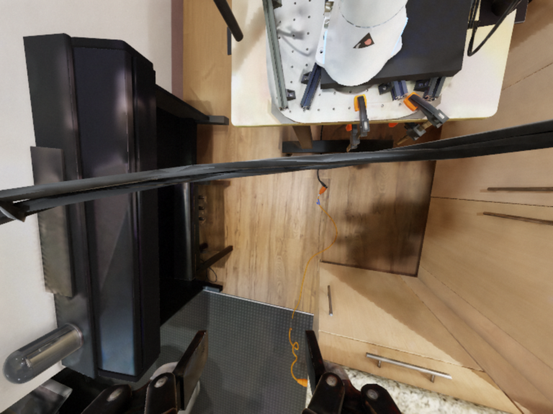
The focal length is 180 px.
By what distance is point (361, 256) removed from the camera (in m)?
1.215

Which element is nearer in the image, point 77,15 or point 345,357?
point 345,357

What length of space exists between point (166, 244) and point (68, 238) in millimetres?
363

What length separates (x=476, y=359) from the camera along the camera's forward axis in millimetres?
539

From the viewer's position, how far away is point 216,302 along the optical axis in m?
1.543

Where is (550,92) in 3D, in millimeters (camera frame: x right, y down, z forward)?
(773, -324, 496)

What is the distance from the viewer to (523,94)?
0.563 metres

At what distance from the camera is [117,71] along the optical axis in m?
0.635

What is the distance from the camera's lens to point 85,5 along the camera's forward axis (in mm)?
821

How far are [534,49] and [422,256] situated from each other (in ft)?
2.998

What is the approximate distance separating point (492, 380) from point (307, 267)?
2.972ft

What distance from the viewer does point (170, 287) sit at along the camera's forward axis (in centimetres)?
140.4

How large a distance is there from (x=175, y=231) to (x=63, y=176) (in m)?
0.465

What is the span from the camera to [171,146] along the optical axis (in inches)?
50.09

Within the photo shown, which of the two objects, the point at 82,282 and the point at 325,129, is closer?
the point at 82,282

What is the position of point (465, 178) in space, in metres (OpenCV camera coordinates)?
(0.820, -0.123, 0.762)

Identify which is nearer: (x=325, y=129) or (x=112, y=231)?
(x=112, y=231)
